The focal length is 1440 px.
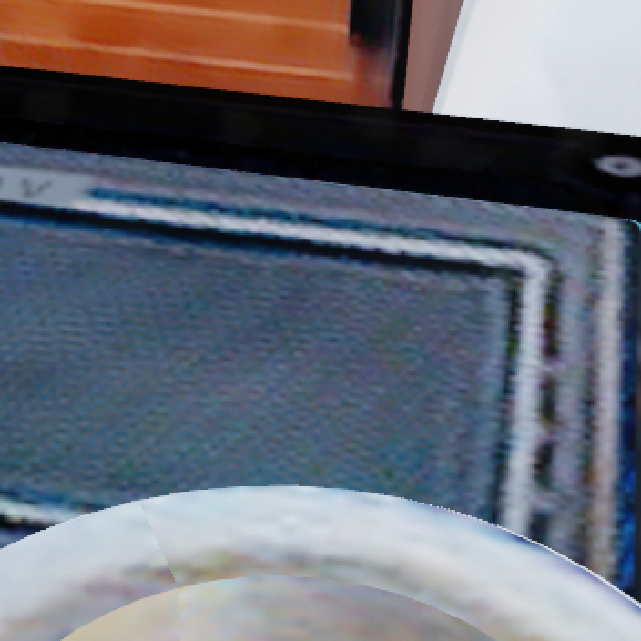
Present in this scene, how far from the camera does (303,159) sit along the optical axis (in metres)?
0.26

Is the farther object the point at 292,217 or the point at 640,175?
the point at 640,175

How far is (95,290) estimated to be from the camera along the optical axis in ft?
0.74

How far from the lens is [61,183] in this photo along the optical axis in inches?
9.52

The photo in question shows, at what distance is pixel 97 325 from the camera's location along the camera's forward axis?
22.2 centimetres

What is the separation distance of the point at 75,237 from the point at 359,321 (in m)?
0.05

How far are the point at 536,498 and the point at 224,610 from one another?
0.11 metres

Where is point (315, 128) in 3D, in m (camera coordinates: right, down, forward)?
(-0.001, -0.036, 0.270)

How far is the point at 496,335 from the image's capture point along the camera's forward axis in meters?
0.22

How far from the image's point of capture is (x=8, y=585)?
96 mm

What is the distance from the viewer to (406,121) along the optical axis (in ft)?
0.90

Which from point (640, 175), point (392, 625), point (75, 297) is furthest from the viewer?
point (640, 175)

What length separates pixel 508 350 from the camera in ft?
0.73

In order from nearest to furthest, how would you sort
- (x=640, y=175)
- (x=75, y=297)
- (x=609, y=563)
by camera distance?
(x=609, y=563)
(x=75, y=297)
(x=640, y=175)

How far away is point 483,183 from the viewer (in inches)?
10.12

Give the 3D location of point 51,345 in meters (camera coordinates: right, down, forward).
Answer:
(-0.041, 0.004, 0.219)

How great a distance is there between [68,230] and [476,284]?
6.7cm

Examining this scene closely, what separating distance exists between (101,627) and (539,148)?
0.622 ft

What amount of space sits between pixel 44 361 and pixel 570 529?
8.2cm

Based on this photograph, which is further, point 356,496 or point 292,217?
point 292,217

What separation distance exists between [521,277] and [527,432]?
0.100ft

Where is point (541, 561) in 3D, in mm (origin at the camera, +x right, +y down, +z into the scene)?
(15, 17, 100)

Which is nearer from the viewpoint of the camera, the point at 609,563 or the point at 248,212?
the point at 609,563
